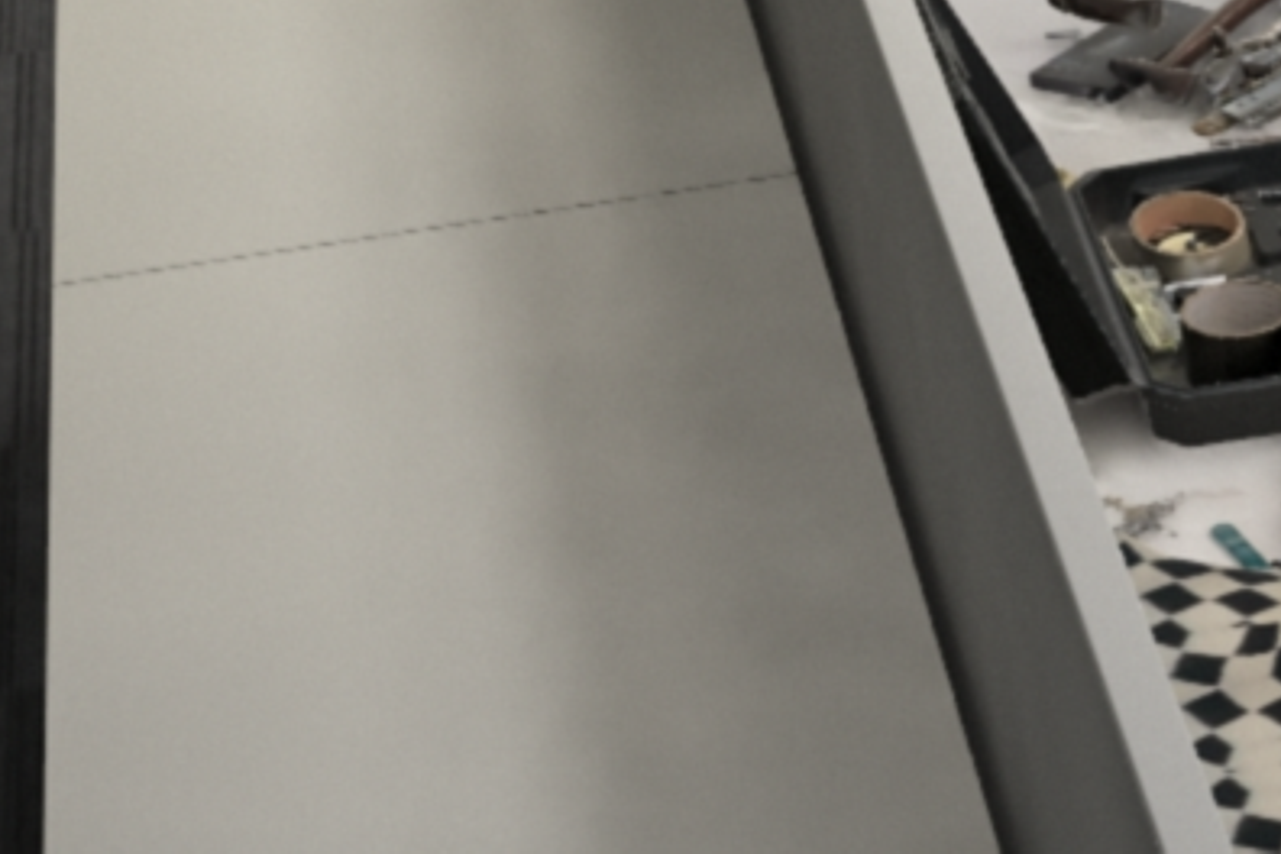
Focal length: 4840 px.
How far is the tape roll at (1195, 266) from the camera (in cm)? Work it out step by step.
Actual span ≈ 8.5 cm
Edges: (1132, 241), (1245, 230)
Span in the image = sqrt((1245 - 1132)^2 + (241 - 230)^2) = 114 px
Distance = focal length * actual span / span in the image = 4840 * 8.5 / 114 = 360.9 cm
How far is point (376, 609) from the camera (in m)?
3.314
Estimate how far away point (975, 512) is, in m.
2.977
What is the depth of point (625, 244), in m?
3.767
